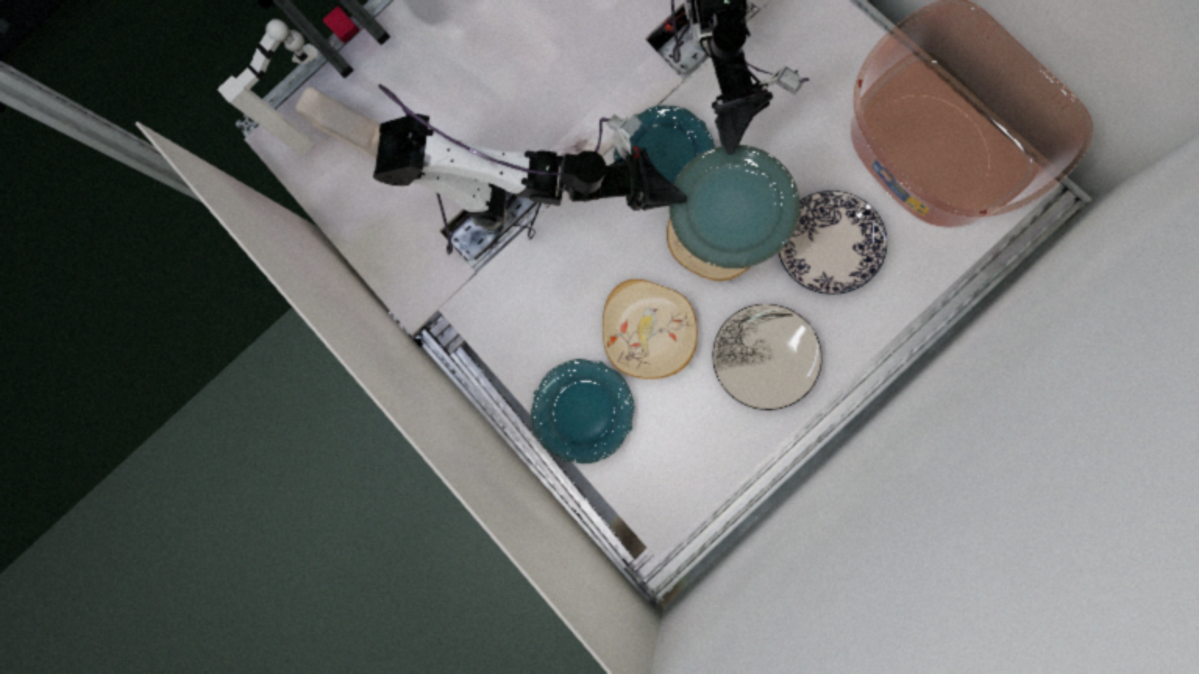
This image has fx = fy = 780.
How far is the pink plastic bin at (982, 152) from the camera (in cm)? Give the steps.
Actual size ≈ 41.4 cm
Opposite edges: (875, 45), (1038, 198)
Size in the image = sqrt((1038 - 875)^2 + (198 - 45)^2) = 224 px
Distance from the camera = focal length * actual size / size in the image = 780 * 41.4 / 224 = 144.2 cm
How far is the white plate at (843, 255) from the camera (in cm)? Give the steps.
Actual size ≈ 21.3 cm
Opposite edges: (817, 291), (855, 195)
Size in the image = sqrt((855 - 817)^2 + (291 - 195)^2) = 103 px
Distance from the camera = focal length * actual size / size in the image = 780 * 21.3 / 103 = 161.3 cm
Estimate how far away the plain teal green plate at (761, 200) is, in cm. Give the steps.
Actual size ≈ 22.6 cm
Opposite edges: (670, 206), (798, 206)
Size in the image = 798 - 670 = 128 px
Distance from the camera = focal length * actual size / size in the image = 780 * 22.6 / 128 = 137.7 cm
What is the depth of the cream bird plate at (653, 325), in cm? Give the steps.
Actual size ≈ 20.3 cm
Opposite edges: (650, 280), (650, 379)
Size in the image = 379 - 280 = 99 px
Distance from the camera = focal length * actual size / size in the image = 780 * 20.3 / 99 = 159.9 cm
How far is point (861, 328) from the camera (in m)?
1.58
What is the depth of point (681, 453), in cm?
158.9
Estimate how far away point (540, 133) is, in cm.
171.9
